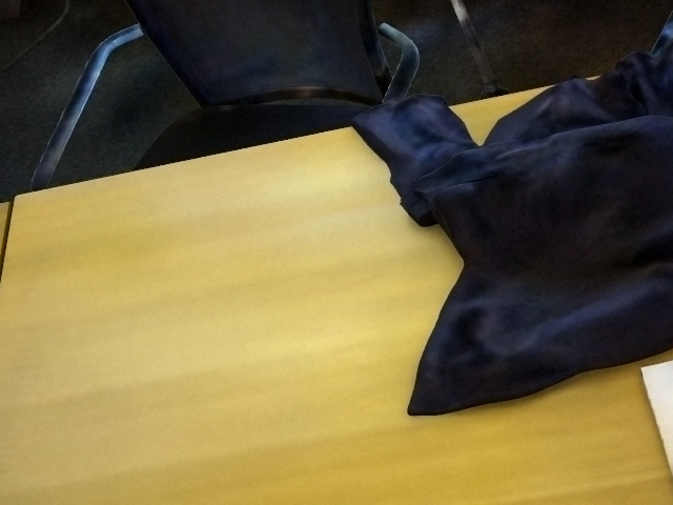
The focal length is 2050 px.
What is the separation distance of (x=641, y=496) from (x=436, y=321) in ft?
1.148

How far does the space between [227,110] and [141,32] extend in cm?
18.8

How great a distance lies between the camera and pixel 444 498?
2.269 meters

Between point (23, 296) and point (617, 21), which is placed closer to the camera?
point (23, 296)

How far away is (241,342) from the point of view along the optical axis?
8.288ft

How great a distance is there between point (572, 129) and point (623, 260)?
24.5cm

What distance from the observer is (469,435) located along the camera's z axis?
91.30 inches

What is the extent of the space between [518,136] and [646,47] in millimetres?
1284

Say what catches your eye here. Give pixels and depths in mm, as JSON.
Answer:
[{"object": "dark blue cloth", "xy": [617, 214], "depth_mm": 2411}]

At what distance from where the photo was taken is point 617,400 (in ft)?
7.511

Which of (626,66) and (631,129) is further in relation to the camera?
(626,66)

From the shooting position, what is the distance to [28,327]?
265.9 centimetres

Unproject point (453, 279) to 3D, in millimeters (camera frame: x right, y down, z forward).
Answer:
(143, 33, 2492)

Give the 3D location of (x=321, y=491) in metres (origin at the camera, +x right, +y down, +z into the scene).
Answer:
(-0.017, 0.272, 2.327)

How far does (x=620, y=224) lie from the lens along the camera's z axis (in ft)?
7.887

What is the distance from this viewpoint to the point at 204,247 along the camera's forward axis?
2.663 m

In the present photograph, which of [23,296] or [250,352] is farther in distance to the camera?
[23,296]

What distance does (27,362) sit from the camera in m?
2.615
